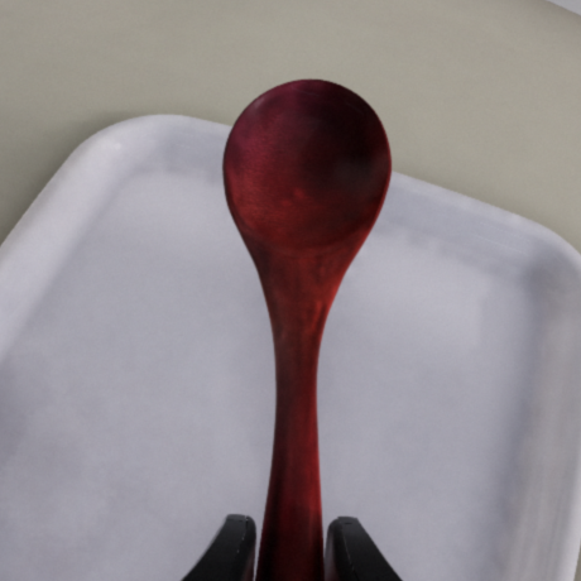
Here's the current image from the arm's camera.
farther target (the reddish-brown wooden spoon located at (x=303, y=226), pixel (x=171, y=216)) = pixel (x=171, y=216)
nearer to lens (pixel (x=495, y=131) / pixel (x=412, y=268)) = pixel (x=412, y=268)
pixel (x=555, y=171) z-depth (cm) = 25.5
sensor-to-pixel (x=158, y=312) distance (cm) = 19.5
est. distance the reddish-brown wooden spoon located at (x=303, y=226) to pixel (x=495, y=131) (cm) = 15.0
